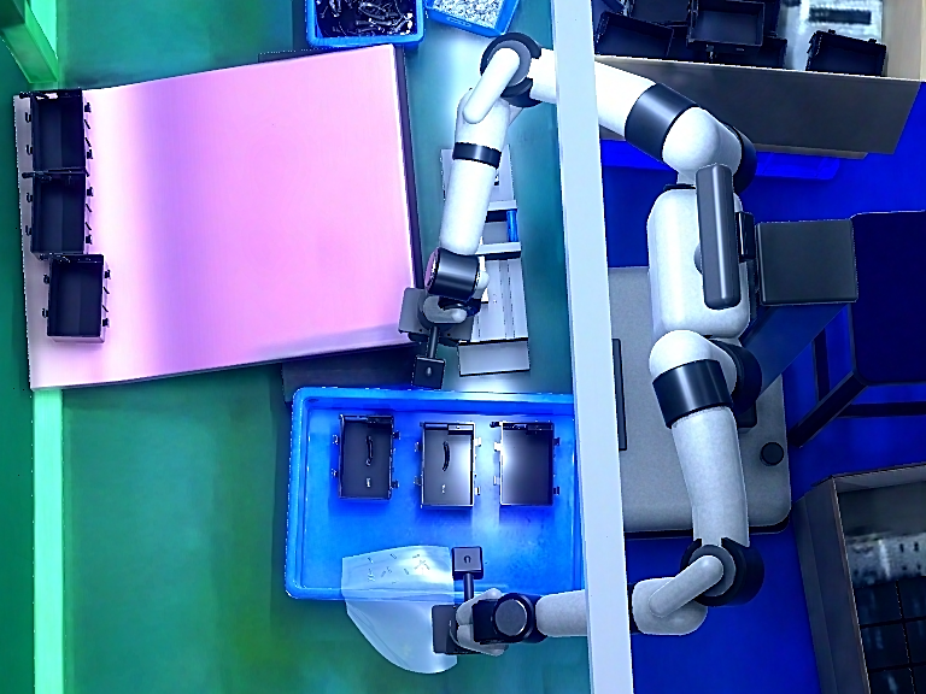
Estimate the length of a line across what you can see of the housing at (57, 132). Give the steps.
Actual span ≈ 12.7 cm
Opposite edges: (54, 89), (60, 170)
Apparent span = sqrt((60 - 54)^2 + (170 - 89)^2) = 81 px
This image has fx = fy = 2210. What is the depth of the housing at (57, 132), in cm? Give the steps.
Distance = focal length * actual span / apparent span = 2210 * 12.7 / 81 = 346.5 cm
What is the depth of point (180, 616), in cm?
322.7
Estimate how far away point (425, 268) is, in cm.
333.1
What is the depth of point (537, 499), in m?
3.262
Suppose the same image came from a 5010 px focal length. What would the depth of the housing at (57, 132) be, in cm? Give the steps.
Distance = focal length * actual span / apparent span = 5010 * 12.7 / 81 = 785.5 cm
